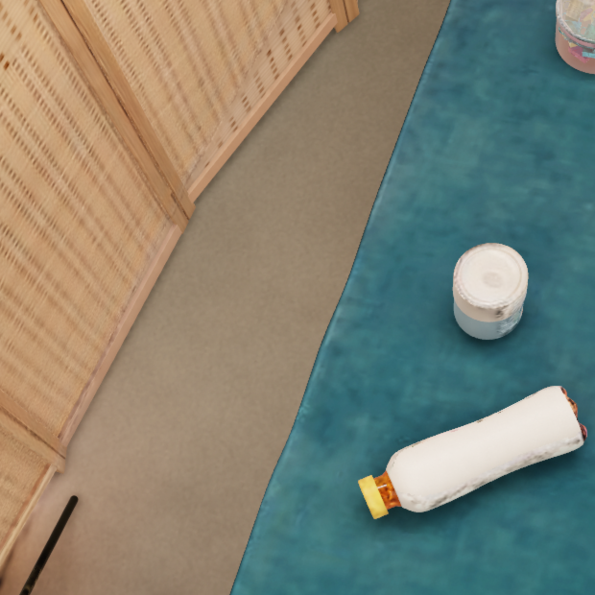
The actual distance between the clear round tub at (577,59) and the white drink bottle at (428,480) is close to 51.9 cm.
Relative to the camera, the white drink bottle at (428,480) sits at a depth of 112.8 cm.
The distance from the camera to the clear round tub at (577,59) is 133.2 cm.
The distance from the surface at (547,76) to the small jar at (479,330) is 33.0 cm.
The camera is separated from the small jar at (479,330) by 121.7 cm.
